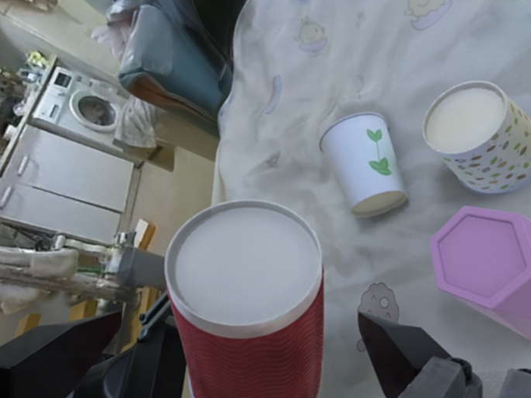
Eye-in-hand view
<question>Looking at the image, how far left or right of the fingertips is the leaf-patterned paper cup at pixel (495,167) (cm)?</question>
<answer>Right: 16.8 cm</answer>
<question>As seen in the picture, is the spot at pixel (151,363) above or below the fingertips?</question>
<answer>Below</answer>
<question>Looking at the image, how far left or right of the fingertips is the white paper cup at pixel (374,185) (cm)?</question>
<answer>Right: 10.3 cm</answer>
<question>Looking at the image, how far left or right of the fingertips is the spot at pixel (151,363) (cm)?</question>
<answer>Left: 6.9 cm</answer>
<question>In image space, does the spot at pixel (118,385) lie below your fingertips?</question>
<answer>Yes</answer>
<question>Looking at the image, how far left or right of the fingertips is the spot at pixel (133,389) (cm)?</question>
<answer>Left: 8.1 cm</answer>
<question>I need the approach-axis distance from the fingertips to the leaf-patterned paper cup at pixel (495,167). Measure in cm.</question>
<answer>~8.0 cm</answer>
